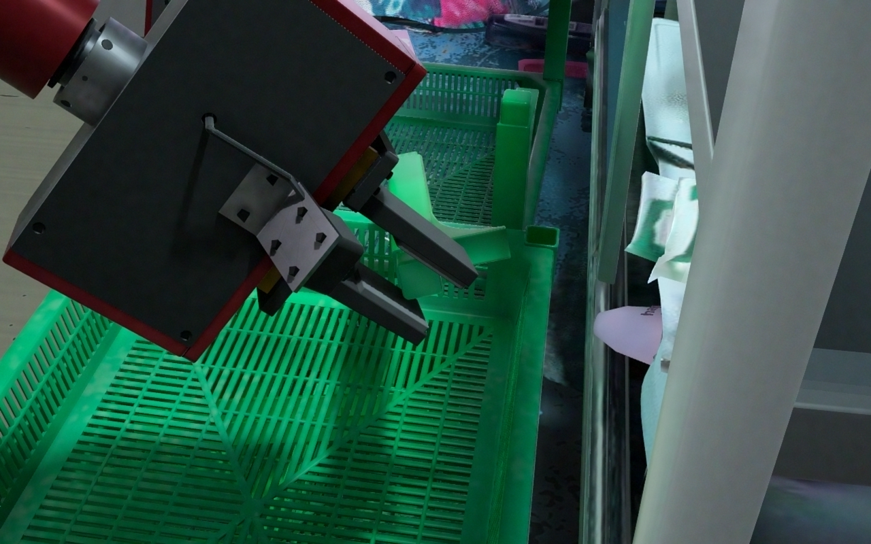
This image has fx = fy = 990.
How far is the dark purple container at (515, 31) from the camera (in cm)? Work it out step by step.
Real size ≈ 3.9 cm
Edge pixels: (514, 47), (518, 15)
Apparent size = √((518 - 514)² + (47 - 15)²) = 32 px
Distance from the camera = focal length · real size / apparent size = 990 · 3.9 / 32 = 120.7 cm
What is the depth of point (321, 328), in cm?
64.4
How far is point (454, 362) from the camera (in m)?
0.62
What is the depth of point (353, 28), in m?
0.35
